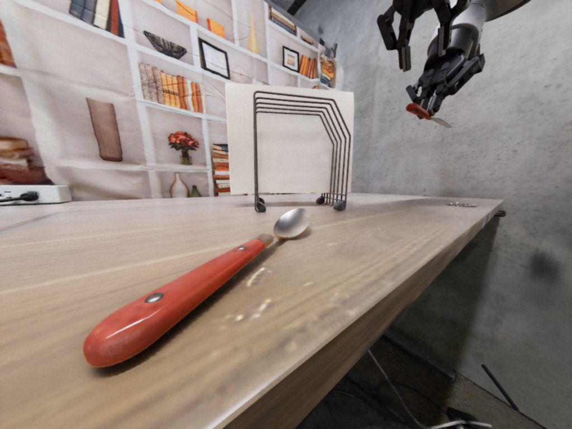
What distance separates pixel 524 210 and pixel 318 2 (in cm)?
186.7

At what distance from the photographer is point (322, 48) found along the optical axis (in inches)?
40.71

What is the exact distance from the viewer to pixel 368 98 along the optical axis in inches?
42.30

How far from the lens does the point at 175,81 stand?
1.939 ft

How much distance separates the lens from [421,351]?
3.038ft

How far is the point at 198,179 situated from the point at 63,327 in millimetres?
693

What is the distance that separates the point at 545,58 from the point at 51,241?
4.338 feet

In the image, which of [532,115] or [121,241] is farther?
[532,115]

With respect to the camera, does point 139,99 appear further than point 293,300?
Yes

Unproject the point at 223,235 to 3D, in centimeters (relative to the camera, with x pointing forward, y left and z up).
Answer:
(18.0, 6.6, -2.2)

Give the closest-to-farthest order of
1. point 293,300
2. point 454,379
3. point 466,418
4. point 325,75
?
point 293,300
point 466,418
point 454,379
point 325,75

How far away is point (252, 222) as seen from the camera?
241mm

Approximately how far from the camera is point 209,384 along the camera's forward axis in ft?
0.151

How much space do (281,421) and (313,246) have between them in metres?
0.108

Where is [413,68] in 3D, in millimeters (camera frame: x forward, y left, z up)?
(882, -661, 756)

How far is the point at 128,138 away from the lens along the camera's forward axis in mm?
532

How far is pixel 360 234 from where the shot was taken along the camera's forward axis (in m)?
0.188

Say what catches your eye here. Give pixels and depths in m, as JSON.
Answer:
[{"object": "dark wire rack", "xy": [343, 205], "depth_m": 0.349}, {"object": "red handled utensil", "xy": [414, 108], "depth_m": 0.347}]
